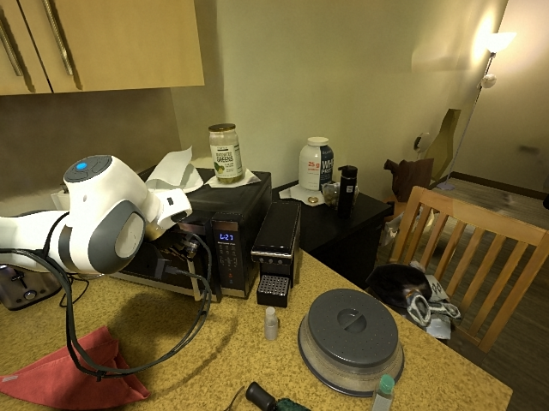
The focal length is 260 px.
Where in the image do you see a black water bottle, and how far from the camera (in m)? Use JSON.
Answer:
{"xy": [348, 195], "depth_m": 1.200}

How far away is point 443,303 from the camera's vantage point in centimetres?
94.4

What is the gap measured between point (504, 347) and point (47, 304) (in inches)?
89.58

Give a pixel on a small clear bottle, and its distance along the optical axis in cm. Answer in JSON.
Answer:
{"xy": [382, 404], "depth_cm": 50.5}

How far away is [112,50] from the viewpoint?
65.7 cm

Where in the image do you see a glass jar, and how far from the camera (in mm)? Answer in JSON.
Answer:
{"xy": [227, 156], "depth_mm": 813}

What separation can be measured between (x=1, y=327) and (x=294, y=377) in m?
0.83

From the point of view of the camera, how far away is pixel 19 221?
367 mm

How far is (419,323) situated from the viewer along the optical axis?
2.540 ft

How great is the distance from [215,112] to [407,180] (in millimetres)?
1490

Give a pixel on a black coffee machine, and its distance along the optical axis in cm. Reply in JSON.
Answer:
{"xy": [274, 241], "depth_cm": 71.5}

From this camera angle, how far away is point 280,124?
4.882 feet

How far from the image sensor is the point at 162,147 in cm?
112.5

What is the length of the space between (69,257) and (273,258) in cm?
45.1

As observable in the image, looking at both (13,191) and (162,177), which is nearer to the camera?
(162,177)

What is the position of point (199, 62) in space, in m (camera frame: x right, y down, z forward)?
(-0.231, -0.439, 0.798)

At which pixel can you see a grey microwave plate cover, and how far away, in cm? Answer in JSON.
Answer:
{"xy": [359, 317], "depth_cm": 65.3}

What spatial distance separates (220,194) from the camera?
79.4 centimetres

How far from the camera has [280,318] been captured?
74.8cm

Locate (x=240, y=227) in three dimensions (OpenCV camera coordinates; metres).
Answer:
(-0.088, 0.057, 0.678)

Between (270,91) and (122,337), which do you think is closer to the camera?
(122,337)

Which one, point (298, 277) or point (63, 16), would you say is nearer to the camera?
point (63, 16)
